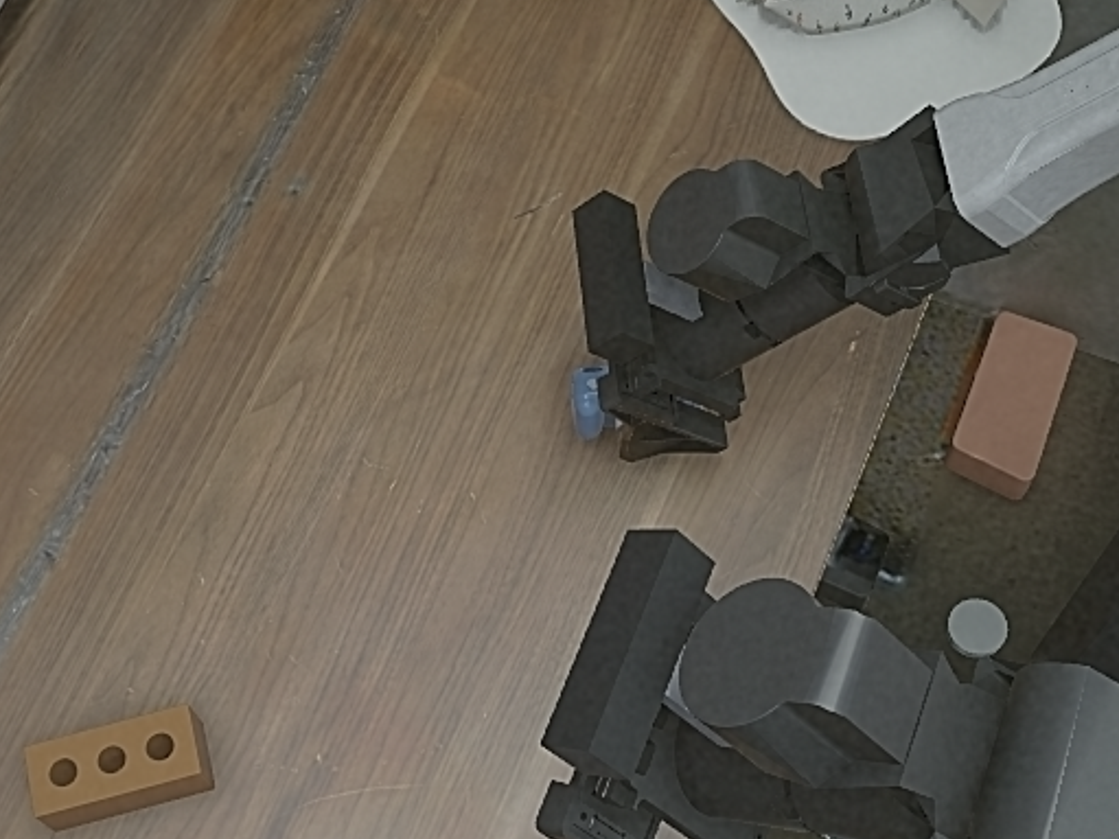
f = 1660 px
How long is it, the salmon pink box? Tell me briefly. It comes to about 0.22 meters.
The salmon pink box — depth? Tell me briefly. That's 2.00 meters.
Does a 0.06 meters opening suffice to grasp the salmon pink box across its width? No
